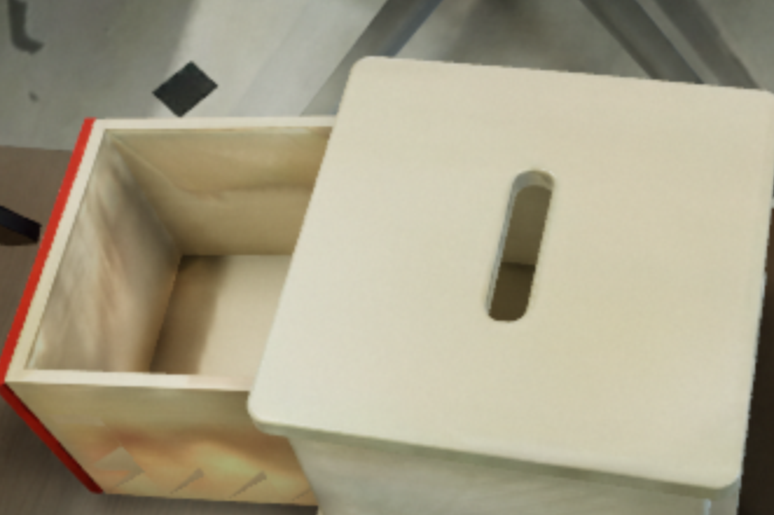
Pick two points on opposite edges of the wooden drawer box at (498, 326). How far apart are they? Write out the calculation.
Real size ≈ 25.0 cm
Opposite edges: (32, 269), (755, 358)
Size in the image = √((755 − 32)² + (358 − 269)²) = 728 px
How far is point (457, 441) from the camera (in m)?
0.43
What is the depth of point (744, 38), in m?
1.54
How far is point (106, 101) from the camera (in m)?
1.59
